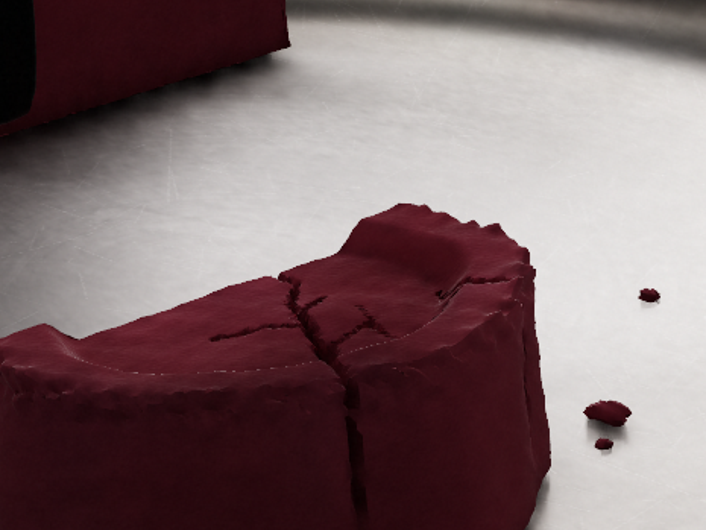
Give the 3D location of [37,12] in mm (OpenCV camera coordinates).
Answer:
(-48, -38, 553)

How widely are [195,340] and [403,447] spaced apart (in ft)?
0.113

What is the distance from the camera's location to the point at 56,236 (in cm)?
52.2

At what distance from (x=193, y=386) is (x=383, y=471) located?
2.3 centimetres

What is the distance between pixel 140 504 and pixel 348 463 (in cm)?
2.4

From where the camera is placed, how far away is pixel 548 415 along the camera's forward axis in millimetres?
466

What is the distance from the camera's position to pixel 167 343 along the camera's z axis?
1.416ft

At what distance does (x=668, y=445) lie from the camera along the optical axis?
458mm

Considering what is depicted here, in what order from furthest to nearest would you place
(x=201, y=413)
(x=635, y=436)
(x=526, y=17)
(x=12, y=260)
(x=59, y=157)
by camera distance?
(x=526, y=17)
(x=59, y=157)
(x=12, y=260)
(x=635, y=436)
(x=201, y=413)

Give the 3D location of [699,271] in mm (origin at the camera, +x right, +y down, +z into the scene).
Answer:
(48, 1, 509)

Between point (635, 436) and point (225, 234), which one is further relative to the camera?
point (225, 234)

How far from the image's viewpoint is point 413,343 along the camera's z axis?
1.353 ft

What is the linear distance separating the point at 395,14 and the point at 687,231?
0.323ft

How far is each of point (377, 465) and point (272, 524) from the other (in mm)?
13

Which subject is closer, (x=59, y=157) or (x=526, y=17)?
(x=59, y=157)

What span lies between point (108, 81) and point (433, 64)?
0.055 meters

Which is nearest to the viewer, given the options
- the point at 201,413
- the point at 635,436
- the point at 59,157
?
the point at 201,413

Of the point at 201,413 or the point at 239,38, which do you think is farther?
the point at 239,38

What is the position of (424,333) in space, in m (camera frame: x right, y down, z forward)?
(0.008, 0.008, 0.415)

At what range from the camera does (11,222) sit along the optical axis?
20.73 inches

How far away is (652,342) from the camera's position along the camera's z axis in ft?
1.598

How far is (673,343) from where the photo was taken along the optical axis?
48.7cm

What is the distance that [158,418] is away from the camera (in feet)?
1.337
